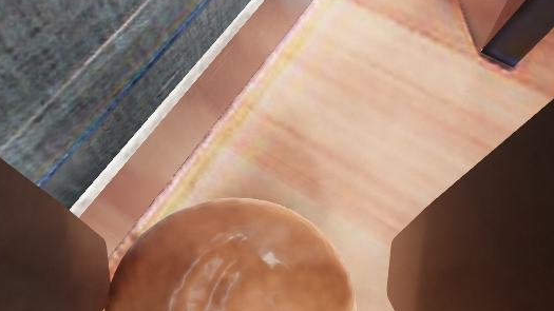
Camera-to-point x=535, y=73 range?
Options: 72 mm | 24 mm | 125 mm | 41 mm
125 mm
Need the farther of point x=33, y=153 and point x=287, y=85 from the camera.
Options: point x=33, y=153 | point x=287, y=85
point x=33, y=153
What's the depth to point x=55, y=116?
Options: 74 mm | 222 mm | 106 mm | 154 mm
154 mm
Tell me how far into the scene point x=395, y=78 sits, measured from the camera.
Options: 239 mm | 904 mm | 465 mm | 123 mm
123 mm
Say the depth of point x=186, y=305.
Options: 39 mm | 25 mm | 16 mm | 60 mm
60 mm
What depth would a depth sensor at the camera report for point x=64, y=157?
Options: 318 mm | 170 mm
170 mm
